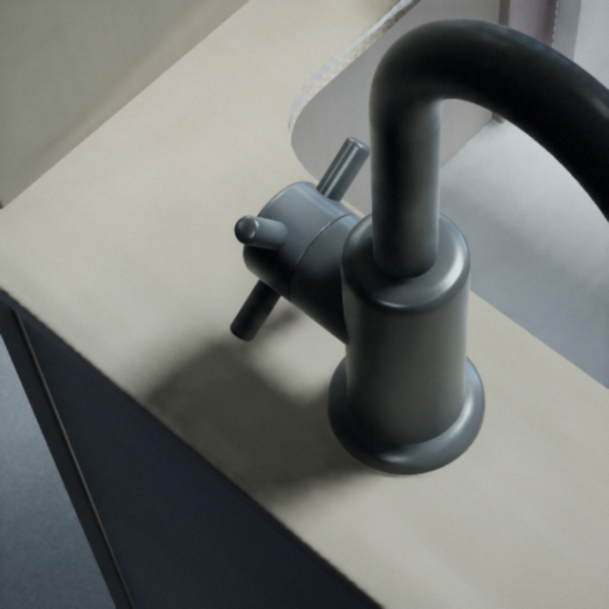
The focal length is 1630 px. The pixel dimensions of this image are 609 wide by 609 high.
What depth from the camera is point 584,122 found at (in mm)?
317

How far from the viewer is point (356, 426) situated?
493mm

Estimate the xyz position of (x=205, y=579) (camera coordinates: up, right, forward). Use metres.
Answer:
(-0.113, -0.041, 0.675)

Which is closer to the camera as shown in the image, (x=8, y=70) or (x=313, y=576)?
(x=8, y=70)

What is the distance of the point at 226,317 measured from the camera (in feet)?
1.719

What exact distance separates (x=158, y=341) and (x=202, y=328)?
0.047 ft

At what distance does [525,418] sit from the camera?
499 mm

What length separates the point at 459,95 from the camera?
1.113 ft

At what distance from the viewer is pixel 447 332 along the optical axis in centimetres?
44.1

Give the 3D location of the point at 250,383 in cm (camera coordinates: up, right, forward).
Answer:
(-2.5, -1.7, 51.1)

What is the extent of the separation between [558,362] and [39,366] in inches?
8.51

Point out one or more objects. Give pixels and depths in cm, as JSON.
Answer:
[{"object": "grey tap handle", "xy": [315, 212], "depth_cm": 46.3}, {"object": "grey faucet spout", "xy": [441, 46], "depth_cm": 33.8}]

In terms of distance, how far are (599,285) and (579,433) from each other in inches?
11.99

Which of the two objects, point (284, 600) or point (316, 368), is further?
point (284, 600)

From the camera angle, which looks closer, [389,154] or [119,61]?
[389,154]

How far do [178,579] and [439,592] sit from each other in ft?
0.866

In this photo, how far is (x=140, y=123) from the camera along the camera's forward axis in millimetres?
567

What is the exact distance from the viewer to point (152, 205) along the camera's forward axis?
54.9 centimetres
